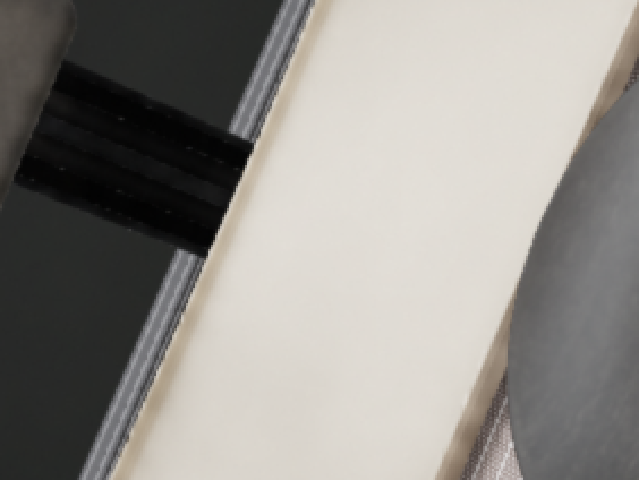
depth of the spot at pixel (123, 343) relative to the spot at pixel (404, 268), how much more 168.6 centimeters
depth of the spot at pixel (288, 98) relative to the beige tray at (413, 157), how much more 11.5 centimeters
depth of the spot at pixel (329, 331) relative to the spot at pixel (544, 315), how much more 14.6 centimeters
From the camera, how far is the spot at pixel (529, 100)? 60.9 centimeters
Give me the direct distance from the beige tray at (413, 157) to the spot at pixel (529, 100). 7.7 centimeters
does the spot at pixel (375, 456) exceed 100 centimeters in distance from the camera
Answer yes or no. no
